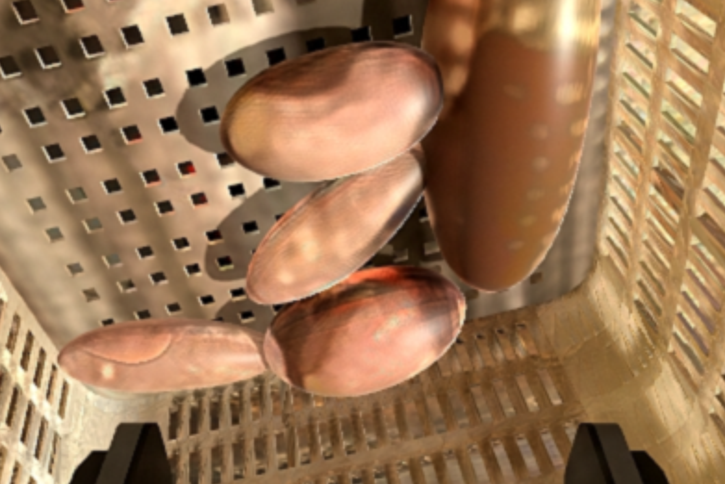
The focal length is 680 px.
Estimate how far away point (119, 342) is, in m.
0.370
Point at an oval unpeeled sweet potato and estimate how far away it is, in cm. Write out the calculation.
Location: (342, 99)
Opposite edges: (220, 141), (443, 85)
Size in the image = sqrt((443 - 220)^2 + (141 - 85)^2) = 230 px
Real size ≈ 9.9 cm
Depth = focal length * real size / size in the image = 680 * 9.9 / 230 = 29.3 cm
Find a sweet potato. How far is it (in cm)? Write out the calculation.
Location: (516, 82)
Opposite edges: (443, 90), (591, 102)
Size in the image = sqrt((591 - 443)^2 + (102 - 90)^2) = 148 px
Real size ≈ 6.2 cm
Depth = focal length * real size / size in the image = 680 * 6.2 / 148 = 28.5 cm
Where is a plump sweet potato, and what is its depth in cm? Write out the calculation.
Location: (388, 325)
Opposite edges: (276, 372), (459, 290)
Size in the image = sqrt((459 - 276)^2 + (372 - 290)^2) = 201 px
Real size ≈ 11.2 cm
Depth = focal length * real size / size in the image = 680 * 11.2 / 201 = 37.9 cm
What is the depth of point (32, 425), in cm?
35.9
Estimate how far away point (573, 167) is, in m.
0.305
